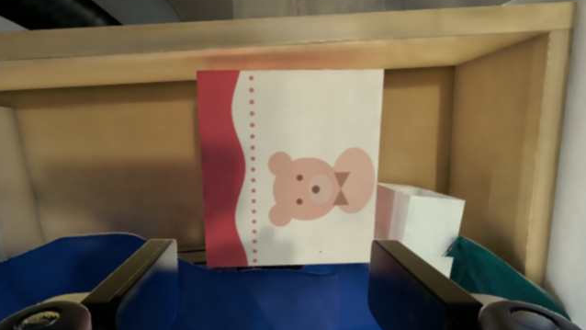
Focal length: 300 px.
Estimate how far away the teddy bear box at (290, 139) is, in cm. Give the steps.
Actual size ≈ 12.8 cm
Edge pixels: (290, 70), (291, 264)
Apparent size = √((291 − 290)² + (264 − 70)²) = 194 px
Depth = focal length × actual size / apparent size = 300 × 12.8 / 194 = 19.8 cm
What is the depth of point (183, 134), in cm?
25.6
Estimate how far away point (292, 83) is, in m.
0.187
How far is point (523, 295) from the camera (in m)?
0.195
